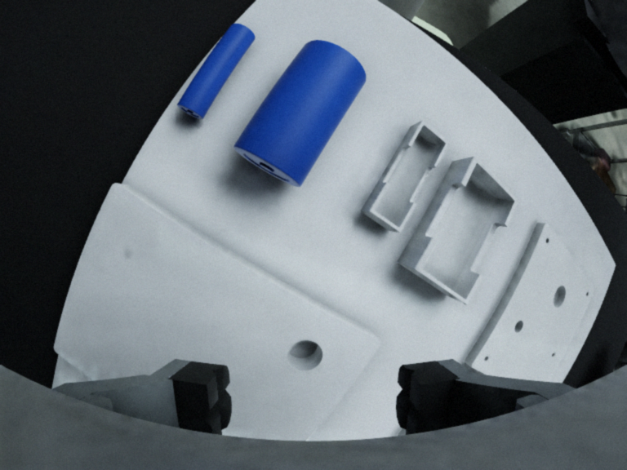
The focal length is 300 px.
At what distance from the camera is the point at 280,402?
0.441ft

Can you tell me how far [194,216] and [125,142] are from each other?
5.9 centimetres

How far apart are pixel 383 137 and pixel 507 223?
8.3 cm

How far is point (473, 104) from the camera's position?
0.151m

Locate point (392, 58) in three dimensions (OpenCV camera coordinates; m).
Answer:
(0.044, -0.098, 0.141)

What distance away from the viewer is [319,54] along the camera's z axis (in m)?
0.105

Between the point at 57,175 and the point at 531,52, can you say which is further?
the point at 531,52

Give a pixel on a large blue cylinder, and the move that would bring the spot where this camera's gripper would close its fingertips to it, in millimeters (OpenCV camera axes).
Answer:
(300, 122), offset (-5, -84, 33)

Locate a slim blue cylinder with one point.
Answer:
[233, 40]

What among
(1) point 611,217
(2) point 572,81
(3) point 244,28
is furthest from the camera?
(2) point 572,81

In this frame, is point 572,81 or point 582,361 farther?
point 572,81

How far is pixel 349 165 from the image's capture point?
0.468 feet

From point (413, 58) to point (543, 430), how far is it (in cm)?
17.6

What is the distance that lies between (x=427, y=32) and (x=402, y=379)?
0.191 meters

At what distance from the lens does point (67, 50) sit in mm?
116

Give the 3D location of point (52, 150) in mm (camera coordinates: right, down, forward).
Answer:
(-153, -50, 122)

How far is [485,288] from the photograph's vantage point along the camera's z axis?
0.533 ft

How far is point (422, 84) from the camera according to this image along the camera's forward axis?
0.145m

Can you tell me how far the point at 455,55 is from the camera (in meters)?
0.153
